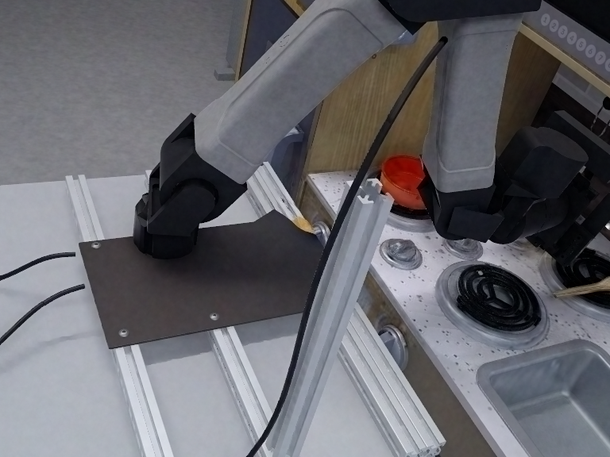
For my depth test, please say which of the spot at pixel (26, 44) and the wooden utensil near (561, 293) is the farther object. spot at pixel (26, 44)
Does the spot at pixel (403, 13) lie farther from the camera than the stove knob near (395, 247)? Return a boolean. False
Find which of the spot at pixel (461, 161) and the spot at pixel (153, 79) lies farther from the camera. spot at pixel (153, 79)
Straight-line distance, the wooden utensil near (561, 293) to the spot at pixel (484, 320)? Give it in centimetres. Just the number. 12.4
Camera-to-spot at pixel (148, 128) range? Give it in centimetres. Just the number. 202.8
How much farther from the camera is the spot at pixel (600, 280) than the spot at pixel (484, 320)? Give it in centimetres. Just the number. 11.2
